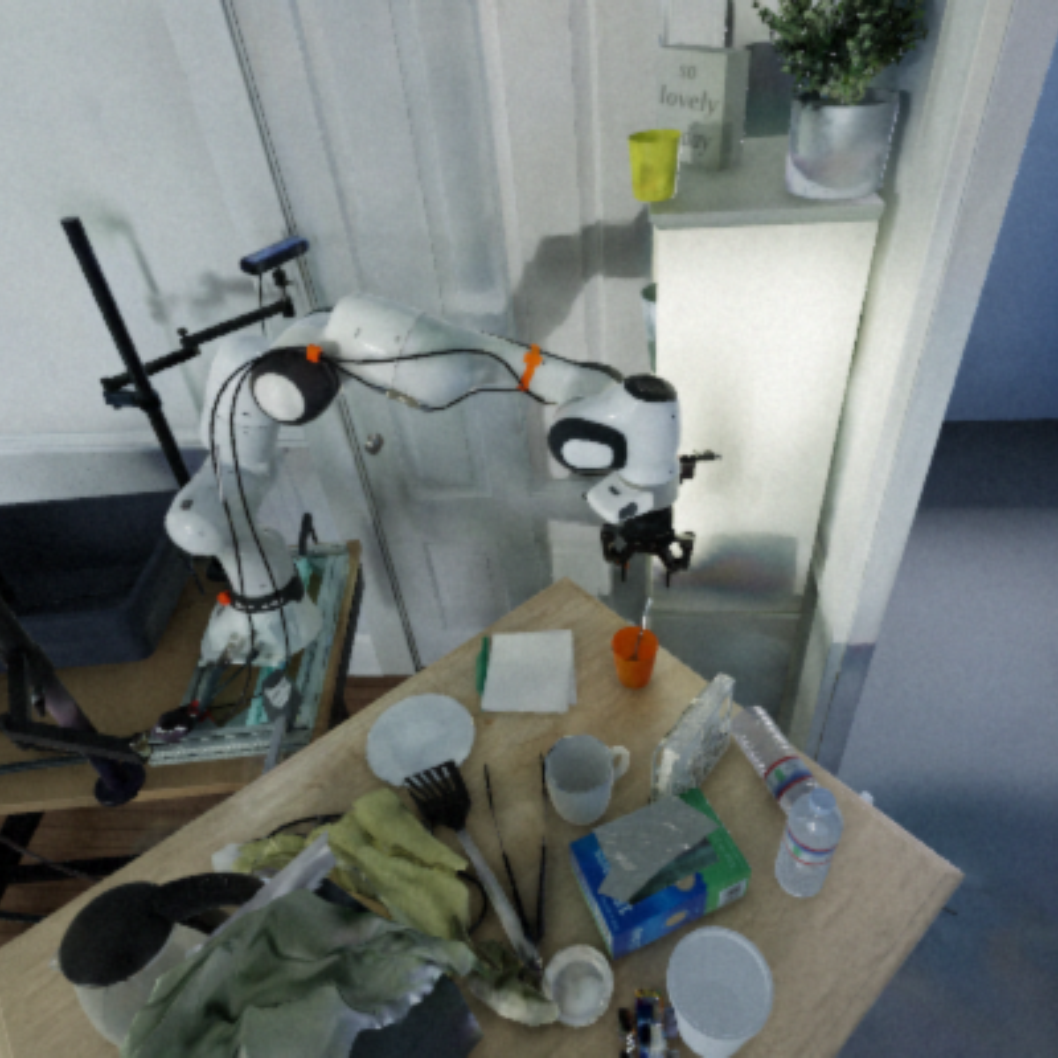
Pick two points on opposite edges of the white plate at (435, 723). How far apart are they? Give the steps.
True size ≈ 17.3 cm
Opposite edges: (372, 769), (467, 708)
Size in pixels = √((467 - 372)² + (769 - 708)²) = 113 px
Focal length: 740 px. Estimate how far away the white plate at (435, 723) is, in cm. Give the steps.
Depth = focal length · true size / size in pixels = 740 · 17.3 / 113 = 113.3 cm
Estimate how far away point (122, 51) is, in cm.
139.7
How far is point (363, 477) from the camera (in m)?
1.99
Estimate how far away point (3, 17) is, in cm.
137.4
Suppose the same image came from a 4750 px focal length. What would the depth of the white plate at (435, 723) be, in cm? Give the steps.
Depth = focal length · true size / size in pixels = 4750 · 17.3 / 113 = 727.2 cm
